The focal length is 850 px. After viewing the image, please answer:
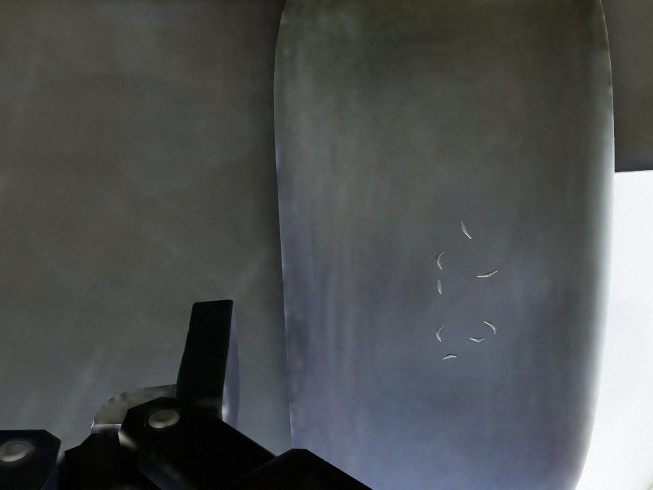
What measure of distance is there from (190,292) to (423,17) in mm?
104

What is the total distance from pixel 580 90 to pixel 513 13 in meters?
0.021

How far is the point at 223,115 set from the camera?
0.696 ft

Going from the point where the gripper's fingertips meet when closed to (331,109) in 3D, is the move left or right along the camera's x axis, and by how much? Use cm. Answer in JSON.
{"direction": "left", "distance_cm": 2.4}

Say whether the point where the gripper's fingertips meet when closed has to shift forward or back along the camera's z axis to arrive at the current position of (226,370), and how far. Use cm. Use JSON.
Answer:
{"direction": "back", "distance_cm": 4.1}

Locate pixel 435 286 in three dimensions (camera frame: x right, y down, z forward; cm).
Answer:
(2.3, 0.9, 17.8)

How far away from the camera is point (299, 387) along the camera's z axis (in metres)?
0.200

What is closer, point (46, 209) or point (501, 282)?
point (501, 282)

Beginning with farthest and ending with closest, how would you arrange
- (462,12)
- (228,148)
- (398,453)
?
(228,148)
(398,453)
(462,12)

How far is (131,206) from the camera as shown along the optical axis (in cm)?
22.0

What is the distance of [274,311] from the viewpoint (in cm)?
23.3

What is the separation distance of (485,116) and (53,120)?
10.9 cm

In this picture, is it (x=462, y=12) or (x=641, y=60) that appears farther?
(x=641, y=60)

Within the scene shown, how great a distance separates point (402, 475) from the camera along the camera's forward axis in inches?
7.71

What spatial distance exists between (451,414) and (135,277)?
0.304 ft

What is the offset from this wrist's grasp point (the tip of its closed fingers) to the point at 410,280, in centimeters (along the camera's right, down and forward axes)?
(-0.8, -0.5, 0.5)

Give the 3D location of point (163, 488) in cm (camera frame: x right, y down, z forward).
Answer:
(-2.0, 3.0, 10.3)

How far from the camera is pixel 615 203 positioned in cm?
22.0

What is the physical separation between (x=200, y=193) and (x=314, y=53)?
0.064 metres

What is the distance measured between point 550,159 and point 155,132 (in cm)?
9.9

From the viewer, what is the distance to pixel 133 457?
0.108 m

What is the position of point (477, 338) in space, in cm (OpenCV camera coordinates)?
(3.2, 2.0, 18.3)

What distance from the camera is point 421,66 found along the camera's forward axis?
0.165 meters

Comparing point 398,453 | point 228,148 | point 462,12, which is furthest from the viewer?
point 228,148

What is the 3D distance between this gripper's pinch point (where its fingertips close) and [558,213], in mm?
29

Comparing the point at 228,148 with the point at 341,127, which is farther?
the point at 228,148

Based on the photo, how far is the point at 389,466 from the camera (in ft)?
0.640
